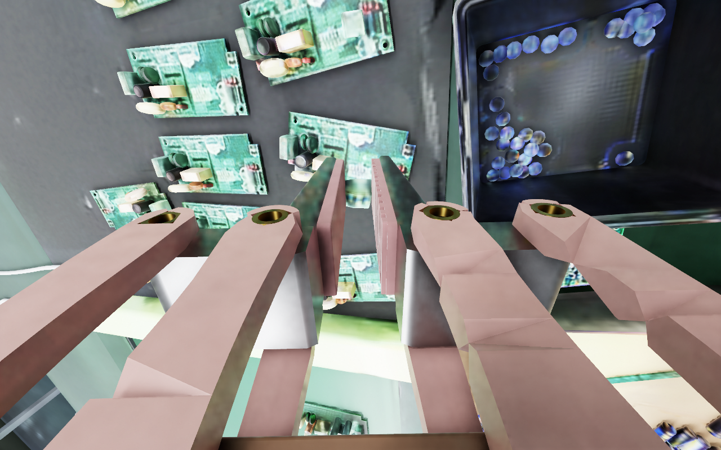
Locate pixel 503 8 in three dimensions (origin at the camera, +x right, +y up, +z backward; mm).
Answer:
(57, 87, -110)

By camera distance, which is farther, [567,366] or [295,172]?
[295,172]

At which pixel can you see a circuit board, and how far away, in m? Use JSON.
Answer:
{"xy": [228, 174], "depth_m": 0.216}

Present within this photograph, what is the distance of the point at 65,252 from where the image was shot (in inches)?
12.53

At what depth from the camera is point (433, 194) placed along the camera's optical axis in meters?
0.19

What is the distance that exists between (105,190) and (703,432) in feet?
1.78

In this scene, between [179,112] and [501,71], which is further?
[179,112]

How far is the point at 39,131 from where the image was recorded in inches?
9.86

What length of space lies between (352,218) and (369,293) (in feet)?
0.22

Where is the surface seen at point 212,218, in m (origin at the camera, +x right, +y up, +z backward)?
(-0.128, 0.006, -0.239)

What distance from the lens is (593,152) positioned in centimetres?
15.5

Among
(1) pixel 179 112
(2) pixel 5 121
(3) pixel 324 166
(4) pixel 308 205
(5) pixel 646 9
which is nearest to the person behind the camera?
(4) pixel 308 205

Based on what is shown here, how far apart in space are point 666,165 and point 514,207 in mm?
78

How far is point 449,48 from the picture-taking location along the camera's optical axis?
15.1 centimetres

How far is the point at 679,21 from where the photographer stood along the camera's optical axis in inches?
4.91

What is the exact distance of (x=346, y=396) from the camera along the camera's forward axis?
0.32m

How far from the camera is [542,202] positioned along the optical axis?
0.161 feet

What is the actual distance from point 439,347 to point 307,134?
167 millimetres
